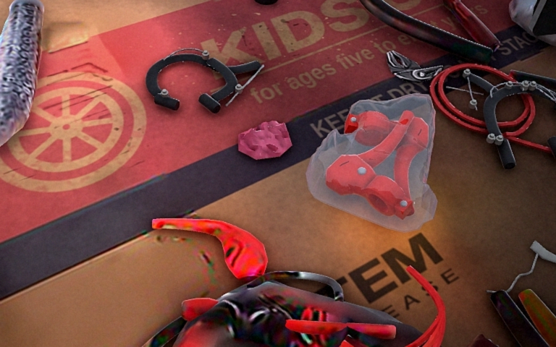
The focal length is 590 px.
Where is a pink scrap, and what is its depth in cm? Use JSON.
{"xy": [277, 142], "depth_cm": 61.3}
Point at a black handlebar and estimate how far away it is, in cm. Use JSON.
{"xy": [405, 26], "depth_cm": 71.8}
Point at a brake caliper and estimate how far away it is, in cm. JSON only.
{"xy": [539, 92], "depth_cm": 67.5}
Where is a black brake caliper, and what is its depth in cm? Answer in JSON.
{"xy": [151, 80], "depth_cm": 65.9}
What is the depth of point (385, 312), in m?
0.50
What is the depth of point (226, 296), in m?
0.48
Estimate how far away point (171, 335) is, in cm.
47.7
